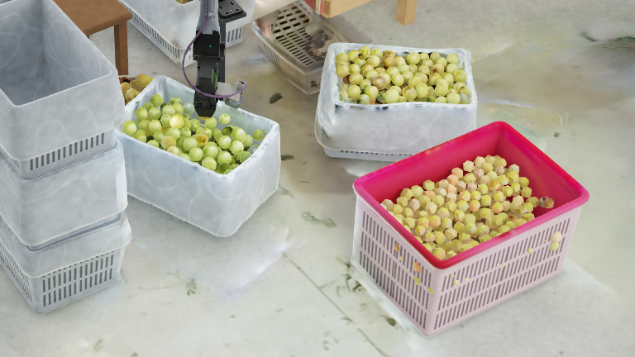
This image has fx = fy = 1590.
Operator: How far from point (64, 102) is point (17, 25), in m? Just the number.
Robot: 0.40
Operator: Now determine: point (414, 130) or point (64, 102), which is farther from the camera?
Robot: point (414, 130)
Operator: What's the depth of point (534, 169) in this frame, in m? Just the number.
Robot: 4.41
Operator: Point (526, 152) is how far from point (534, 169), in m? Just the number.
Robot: 0.05
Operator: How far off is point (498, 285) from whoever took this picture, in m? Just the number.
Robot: 4.29
